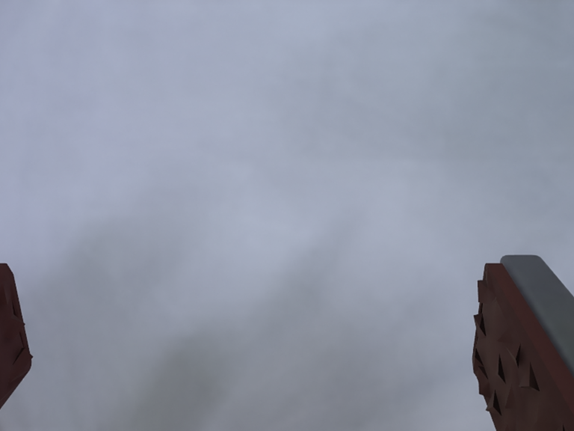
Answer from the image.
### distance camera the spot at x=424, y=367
approx. 16.9 cm

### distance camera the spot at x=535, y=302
approx. 6.1 cm

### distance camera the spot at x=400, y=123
approx. 18.1 cm

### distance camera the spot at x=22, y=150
approx. 17.5 cm

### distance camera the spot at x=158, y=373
approx. 16.0 cm

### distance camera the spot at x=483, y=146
approx. 17.9 cm

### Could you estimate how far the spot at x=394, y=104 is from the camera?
approx. 18.1 cm

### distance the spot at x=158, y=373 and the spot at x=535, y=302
approx. 12.2 cm

